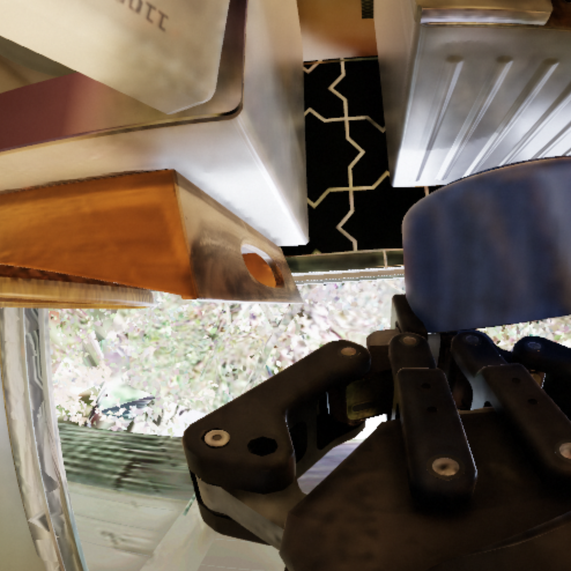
teleop check: sideways distance from claw to the wooden tray near (190, 256)? [centimeters] left by 9.3 cm
How much approach distance remains between the fingertips and the wooden tray near (190, 256)? [centimeters] 2.5 cm
Using the camera on the wrist, should the hand be nudged up or down to point right at the wooden tray near (190, 256)? up
